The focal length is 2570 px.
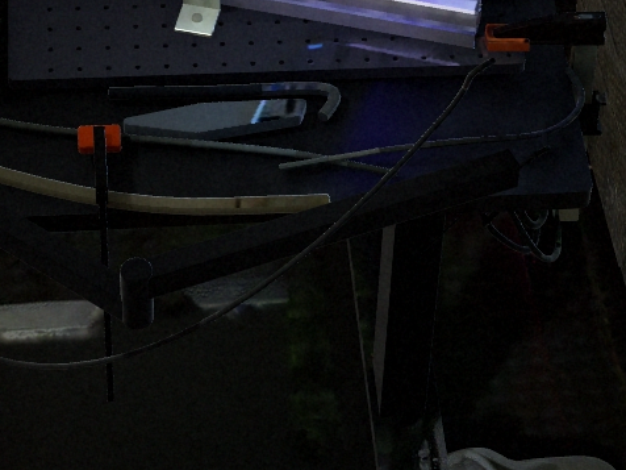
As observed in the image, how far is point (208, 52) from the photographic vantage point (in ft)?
7.389

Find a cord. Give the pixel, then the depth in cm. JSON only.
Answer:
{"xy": [508, 138], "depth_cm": 218.1}

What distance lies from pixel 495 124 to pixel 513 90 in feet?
0.152

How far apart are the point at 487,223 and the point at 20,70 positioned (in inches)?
17.00

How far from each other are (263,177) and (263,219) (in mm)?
37

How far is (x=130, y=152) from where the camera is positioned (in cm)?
219.4

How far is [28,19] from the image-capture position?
2.270 m

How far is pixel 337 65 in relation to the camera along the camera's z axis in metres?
2.248

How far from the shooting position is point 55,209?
7.044 feet

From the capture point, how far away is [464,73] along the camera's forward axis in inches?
89.05

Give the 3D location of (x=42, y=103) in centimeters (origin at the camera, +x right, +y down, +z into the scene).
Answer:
(-23.4, -11.4, 223.0)

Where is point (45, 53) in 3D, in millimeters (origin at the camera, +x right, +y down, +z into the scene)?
(-234, -158, 2243)

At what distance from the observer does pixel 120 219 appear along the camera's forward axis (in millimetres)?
2154

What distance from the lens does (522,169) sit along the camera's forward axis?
2195 mm

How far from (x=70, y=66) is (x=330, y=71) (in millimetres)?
227
